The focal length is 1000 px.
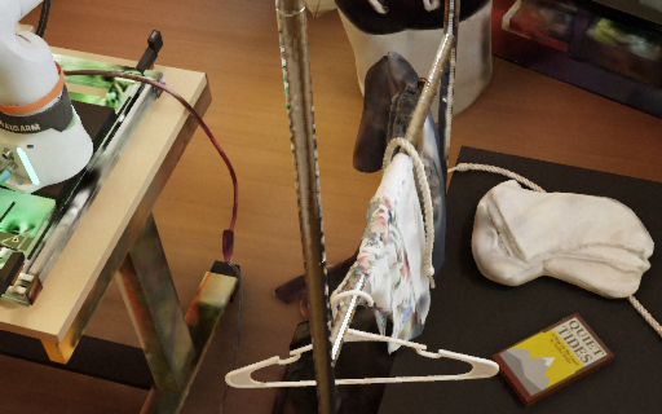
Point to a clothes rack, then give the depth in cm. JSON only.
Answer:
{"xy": [305, 140], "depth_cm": 95.9}

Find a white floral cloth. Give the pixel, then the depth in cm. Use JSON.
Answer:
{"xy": [396, 233], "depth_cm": 148.8}

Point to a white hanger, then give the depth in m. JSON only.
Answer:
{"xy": [480, 369], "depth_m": 1.504}

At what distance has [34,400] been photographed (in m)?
2.281

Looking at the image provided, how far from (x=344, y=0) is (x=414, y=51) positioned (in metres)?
0.229

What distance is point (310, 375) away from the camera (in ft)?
6.893

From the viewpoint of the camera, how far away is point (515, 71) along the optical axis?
2924mm

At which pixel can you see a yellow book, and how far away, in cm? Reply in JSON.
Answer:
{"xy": [548, 352], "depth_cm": 174.6}

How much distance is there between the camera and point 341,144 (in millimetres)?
2766

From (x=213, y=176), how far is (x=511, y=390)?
4.056ft

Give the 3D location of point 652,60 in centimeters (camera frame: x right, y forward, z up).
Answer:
(88.2, 274.3, 40.3)

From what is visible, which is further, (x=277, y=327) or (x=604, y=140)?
(x=604, y=140)

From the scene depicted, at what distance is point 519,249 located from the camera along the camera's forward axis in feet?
6.046

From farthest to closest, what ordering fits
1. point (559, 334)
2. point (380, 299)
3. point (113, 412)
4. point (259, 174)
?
point (259, 174)
point (113, 412)
point (559, 334)
point (380, 299)

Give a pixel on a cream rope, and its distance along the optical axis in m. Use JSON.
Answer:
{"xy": [388, 157], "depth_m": 1.594}

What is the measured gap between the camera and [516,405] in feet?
5.588

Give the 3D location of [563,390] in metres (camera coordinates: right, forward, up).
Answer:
(0.399, 1.718, -0.315)

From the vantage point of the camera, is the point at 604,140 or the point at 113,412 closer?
the point at 113,412

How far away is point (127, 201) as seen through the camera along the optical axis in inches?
66.67

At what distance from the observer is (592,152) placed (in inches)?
106.26

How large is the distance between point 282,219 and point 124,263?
32.36 inches

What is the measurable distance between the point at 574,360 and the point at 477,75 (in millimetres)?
1247
